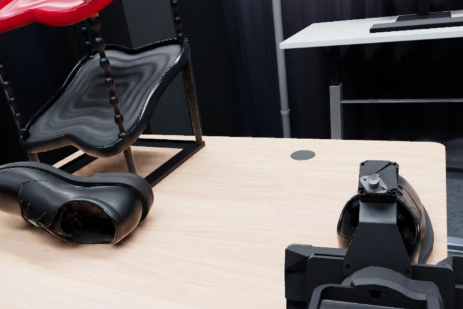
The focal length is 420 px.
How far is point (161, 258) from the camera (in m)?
0.571
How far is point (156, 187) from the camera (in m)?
0.777
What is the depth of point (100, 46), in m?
0.636
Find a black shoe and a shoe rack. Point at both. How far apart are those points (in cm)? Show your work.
Black shoe: pixel (60, 194), depth ≈ 59.5 cm
Shoe rack: pixel (118, 81), depth ≈ 84.1 cm
Offset in the image plane ≈ 21.6 cm
Depth offset = 84.1 - 59.5 = 24.6 cm
Straight-line distance = √(offset in the image plane² + depth offset²) = √(21.6² + 24.6²) = 32.7 cm
